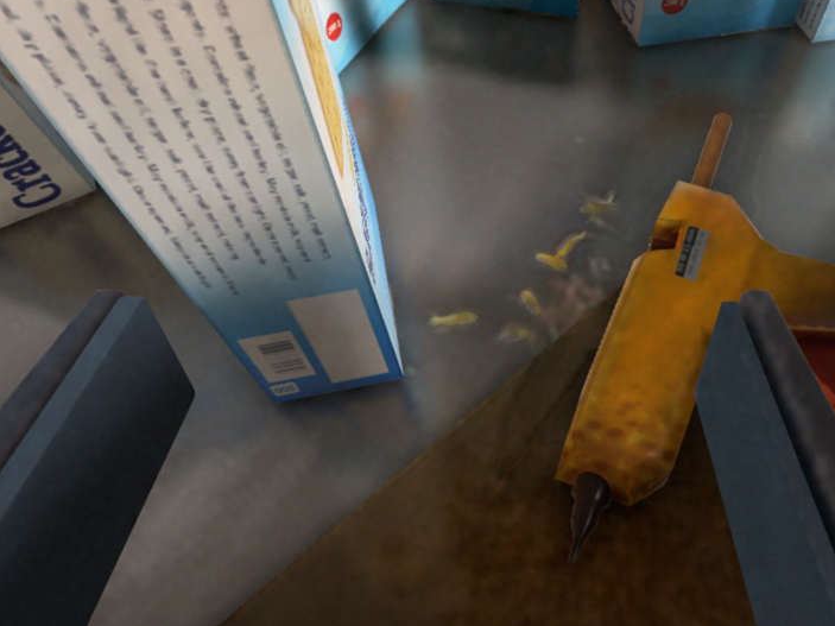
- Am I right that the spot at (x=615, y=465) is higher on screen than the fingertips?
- no
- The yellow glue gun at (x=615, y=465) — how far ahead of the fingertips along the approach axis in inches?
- 2.4 inches
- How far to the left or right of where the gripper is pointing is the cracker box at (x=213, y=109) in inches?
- left 2.4 inches
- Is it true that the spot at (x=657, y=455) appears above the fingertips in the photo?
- no
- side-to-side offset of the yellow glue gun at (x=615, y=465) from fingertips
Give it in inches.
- right 1.9 inches
